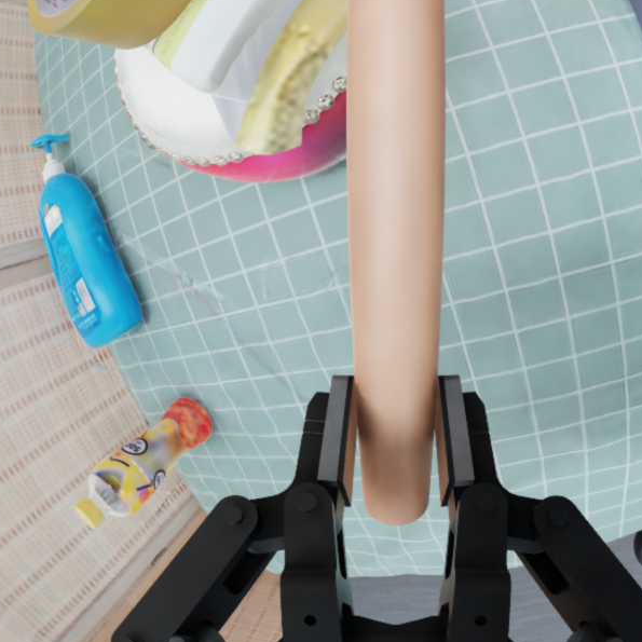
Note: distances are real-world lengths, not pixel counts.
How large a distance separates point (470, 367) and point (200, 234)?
0.301 meters

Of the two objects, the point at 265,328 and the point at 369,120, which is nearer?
the point at 369,120

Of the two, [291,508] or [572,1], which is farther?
[572,1]

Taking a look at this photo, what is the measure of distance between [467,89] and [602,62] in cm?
11.5

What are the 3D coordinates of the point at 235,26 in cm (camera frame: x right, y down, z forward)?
(-4.3, -12.0, 12.9)

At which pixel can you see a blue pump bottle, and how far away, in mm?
(70, 215), 400 mm

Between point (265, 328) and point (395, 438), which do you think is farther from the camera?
point (265, 328)

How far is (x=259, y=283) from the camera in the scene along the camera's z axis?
386mm

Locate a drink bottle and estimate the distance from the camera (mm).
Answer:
[128,467], 374 mm

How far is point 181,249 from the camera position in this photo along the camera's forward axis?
16.24 inches

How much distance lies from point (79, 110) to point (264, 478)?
21.88 inches

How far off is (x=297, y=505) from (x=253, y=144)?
0.151 meters

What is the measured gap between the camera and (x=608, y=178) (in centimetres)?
22.5

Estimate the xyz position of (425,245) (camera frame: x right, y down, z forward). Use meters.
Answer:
(0.026, -0.018, 0.091)

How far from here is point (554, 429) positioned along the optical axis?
1.065ft

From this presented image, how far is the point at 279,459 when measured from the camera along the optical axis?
0.481m

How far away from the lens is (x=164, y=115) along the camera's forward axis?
0.214m

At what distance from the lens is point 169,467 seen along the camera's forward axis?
426 mm

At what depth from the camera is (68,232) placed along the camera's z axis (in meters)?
0.404
